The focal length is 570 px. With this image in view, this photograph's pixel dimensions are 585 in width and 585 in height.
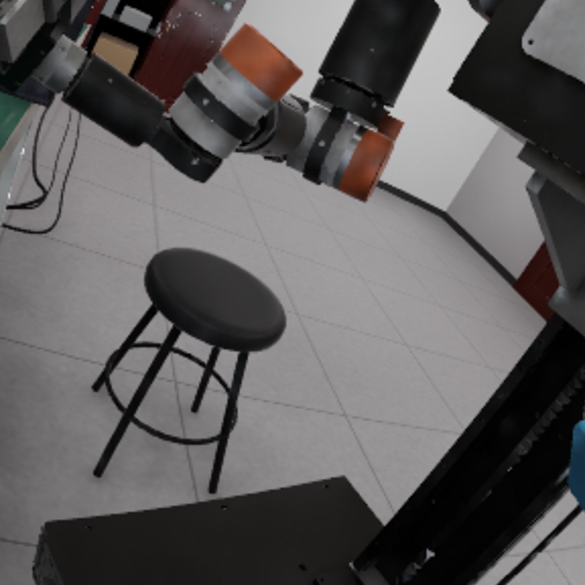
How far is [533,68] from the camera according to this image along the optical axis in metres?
0.349

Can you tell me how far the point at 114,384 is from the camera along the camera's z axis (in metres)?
1.466

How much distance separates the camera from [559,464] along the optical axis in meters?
0.582

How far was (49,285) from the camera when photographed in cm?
167.4

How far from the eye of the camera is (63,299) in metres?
1.655

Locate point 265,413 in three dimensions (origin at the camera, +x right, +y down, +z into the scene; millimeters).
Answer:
(-87, 360, 1683)

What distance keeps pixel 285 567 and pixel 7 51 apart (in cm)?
73.0

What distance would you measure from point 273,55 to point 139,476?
1.073 m

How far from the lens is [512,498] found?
621 millimetres

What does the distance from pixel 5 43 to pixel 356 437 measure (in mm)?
1661

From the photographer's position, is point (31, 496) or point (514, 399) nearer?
point (514, 399)

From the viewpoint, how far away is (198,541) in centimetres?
73.9

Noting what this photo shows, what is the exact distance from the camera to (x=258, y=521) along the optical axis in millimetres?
825

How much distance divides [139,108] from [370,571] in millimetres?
676

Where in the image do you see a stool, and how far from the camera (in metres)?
(200,291), 1.118 metres

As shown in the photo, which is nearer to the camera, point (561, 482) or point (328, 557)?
point (561, 482)

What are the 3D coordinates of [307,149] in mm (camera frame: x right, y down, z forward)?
(16, -171, 670)
